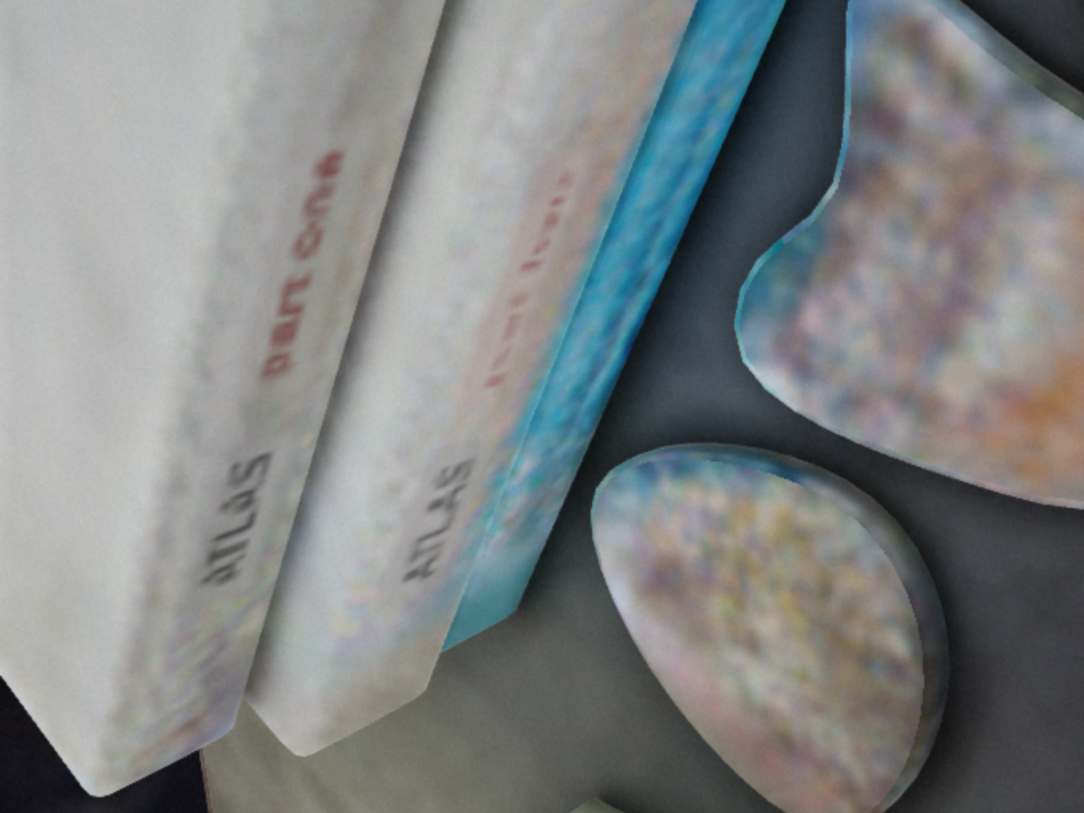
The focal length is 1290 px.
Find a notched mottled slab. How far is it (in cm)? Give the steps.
Pixel: (1038, 229)
Opposite edges: (944, 474), (1080, 91)
Span in the image = sqrt((1080 - 944)^2 + (474 - 91)^2) = 406 px
Actual span: about 5.2 cm
Distance from the camera = focal length * actual span / span in the image = 1290 * 5.2 / 406 = 16.5 cm
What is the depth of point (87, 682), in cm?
19.0
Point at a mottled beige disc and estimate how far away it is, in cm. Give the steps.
Pixel: (722, 556)
Opposite edges: (662, 447), (913, 781)
Span in the image = sqrt((913 - 662)^2 + (781 - 447)^2) = 418 px
Actual span: about 6.2 cm
Distance from the camera = focal length * actual span / span in the image = 1290 * 6.2 / 418 = 19.1 cm
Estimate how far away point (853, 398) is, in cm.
17.9
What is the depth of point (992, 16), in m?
0.16
